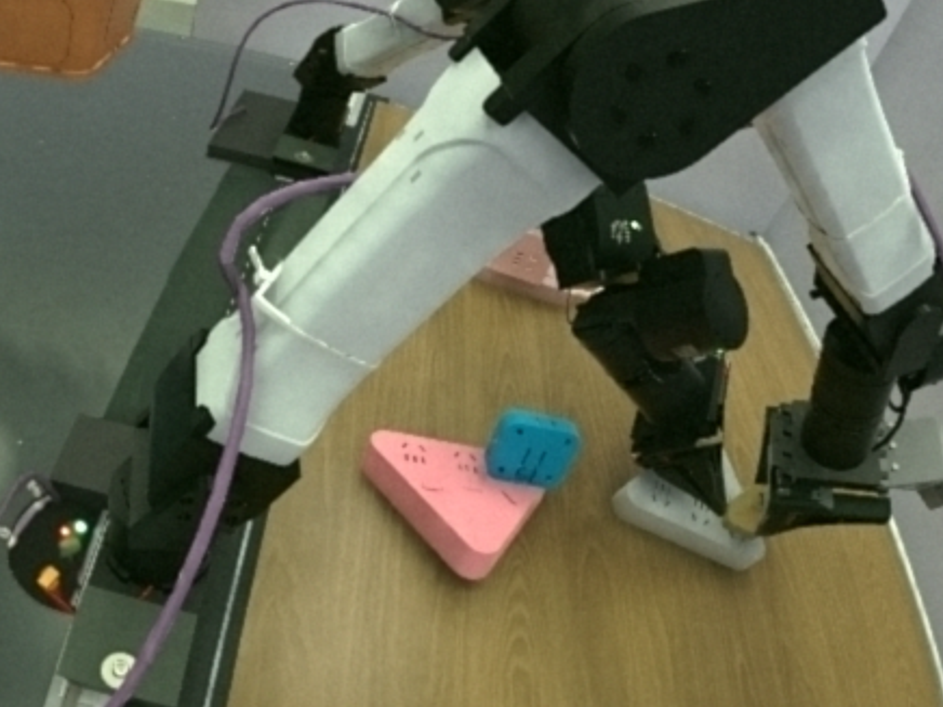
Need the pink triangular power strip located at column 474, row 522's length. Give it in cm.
13.0 cm.
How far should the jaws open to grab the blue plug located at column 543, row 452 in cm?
6.7 cm.
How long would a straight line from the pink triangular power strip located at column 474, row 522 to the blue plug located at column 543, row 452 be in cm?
8.1 cm.
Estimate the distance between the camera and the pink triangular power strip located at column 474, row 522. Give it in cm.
50.2 cm.
